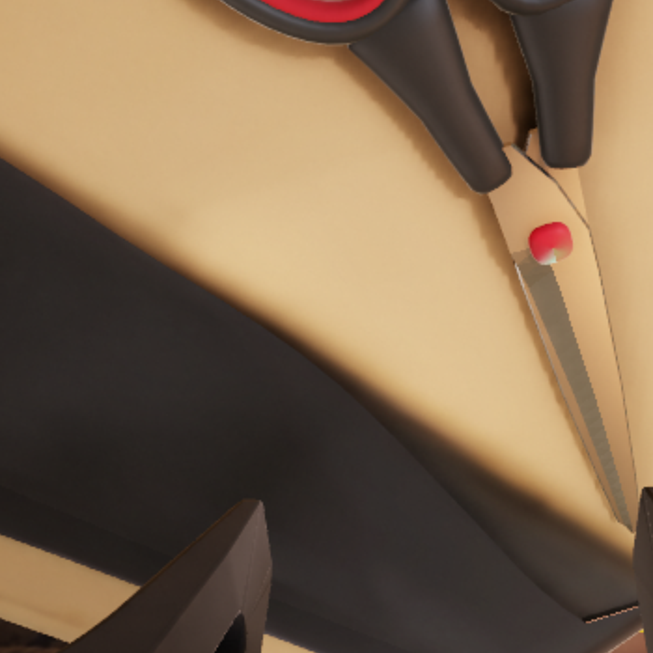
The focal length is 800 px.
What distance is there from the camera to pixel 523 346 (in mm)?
202

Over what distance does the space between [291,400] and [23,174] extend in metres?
0.082

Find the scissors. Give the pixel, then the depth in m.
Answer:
[422, 30], 0.147 m

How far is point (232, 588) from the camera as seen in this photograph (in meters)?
0.098

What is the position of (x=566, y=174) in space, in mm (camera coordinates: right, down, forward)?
(53, -34, 168)

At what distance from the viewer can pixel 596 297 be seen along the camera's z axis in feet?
0.605

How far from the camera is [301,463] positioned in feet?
0.738

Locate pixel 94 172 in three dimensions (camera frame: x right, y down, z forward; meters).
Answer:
(-0.049, -0.034, 0.180)

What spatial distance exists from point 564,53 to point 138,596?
12.0 centimetres

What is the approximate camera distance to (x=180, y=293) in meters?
0.194

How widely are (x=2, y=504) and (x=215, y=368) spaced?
0.079 metres

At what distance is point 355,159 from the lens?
17.4cm

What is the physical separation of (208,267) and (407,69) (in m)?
0.069

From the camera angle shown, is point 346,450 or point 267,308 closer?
point 267,308

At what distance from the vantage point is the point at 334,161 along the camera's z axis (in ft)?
0.573

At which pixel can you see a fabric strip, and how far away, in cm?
(58, 396), 21.4 cm

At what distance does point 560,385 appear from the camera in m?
0.204
